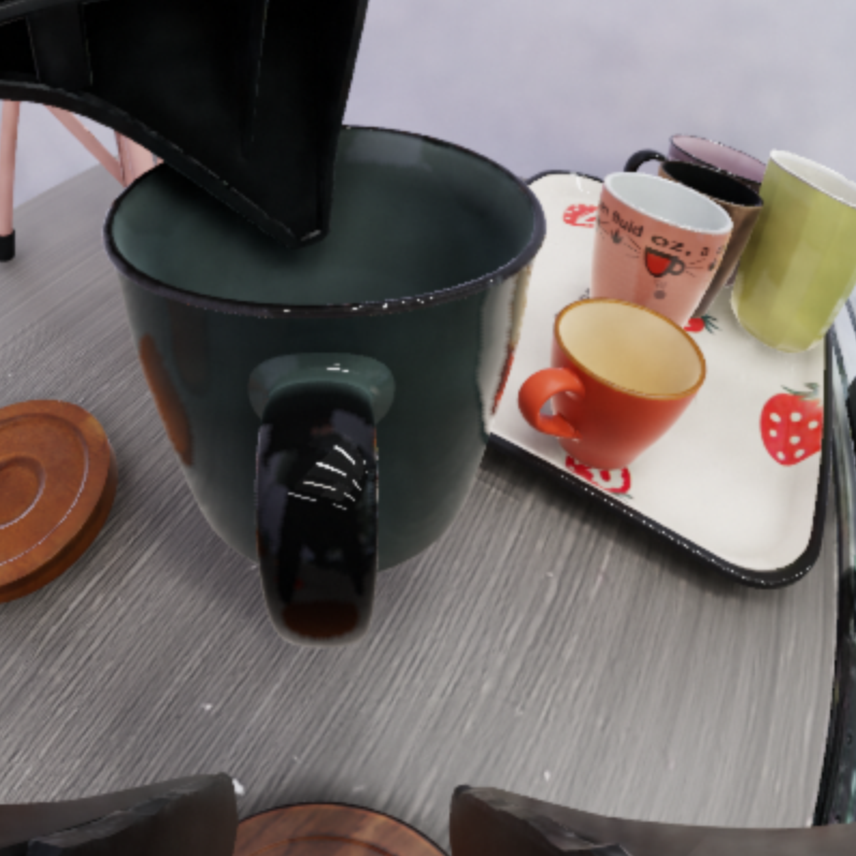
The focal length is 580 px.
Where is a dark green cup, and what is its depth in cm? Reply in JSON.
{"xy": [334, 414], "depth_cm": 7.4}
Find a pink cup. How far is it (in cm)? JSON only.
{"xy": [648, 239], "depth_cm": 22.6}
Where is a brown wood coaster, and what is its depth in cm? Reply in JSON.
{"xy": [24, 467], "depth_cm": 23.8}
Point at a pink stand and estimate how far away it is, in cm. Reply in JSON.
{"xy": [1, 250], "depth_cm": 38.0}
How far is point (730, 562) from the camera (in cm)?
18.5
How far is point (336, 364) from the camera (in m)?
0.087
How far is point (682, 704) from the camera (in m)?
0.167
